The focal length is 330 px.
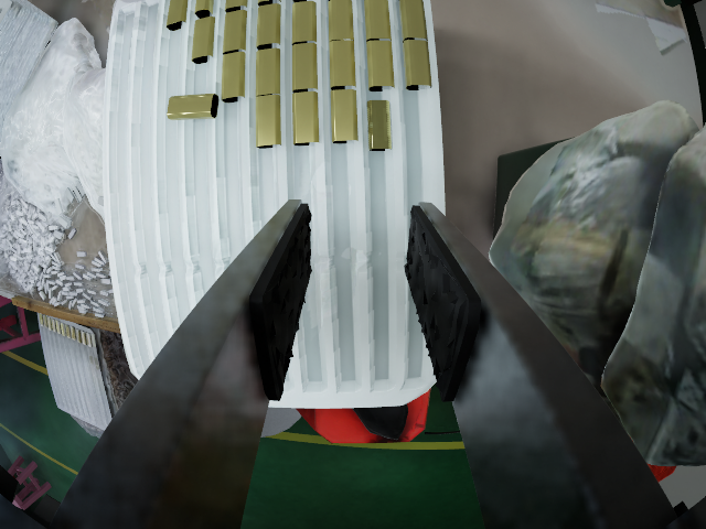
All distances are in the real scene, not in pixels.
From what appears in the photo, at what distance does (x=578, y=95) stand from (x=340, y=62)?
49.1 cm

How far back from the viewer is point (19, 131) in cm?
33.8

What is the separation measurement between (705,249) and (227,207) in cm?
28.9

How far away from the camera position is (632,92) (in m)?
0.42

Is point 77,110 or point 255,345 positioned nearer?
point 255,345

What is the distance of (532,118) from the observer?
17.38 inches

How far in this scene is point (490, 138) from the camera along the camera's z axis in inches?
17.75

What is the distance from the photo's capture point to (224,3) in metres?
0.20

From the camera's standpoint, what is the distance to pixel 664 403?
78 mm

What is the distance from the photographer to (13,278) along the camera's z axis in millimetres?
472

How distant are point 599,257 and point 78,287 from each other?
79.0 centimetres

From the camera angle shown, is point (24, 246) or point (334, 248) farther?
point (24, 246)

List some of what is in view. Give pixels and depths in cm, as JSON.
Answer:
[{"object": "gold metal tube", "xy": [381, 137], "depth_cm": 22.1}, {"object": "white tray", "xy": [92, 408], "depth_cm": 76.6}]

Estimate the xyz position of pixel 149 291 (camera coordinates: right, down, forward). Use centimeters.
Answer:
(-18.4, 2.4, 25.5)

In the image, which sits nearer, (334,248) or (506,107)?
(334,248)

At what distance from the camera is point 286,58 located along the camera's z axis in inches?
8.37

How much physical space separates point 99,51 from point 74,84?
0.21 meters

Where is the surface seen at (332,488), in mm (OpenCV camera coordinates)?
(-104, 1139, 1381)
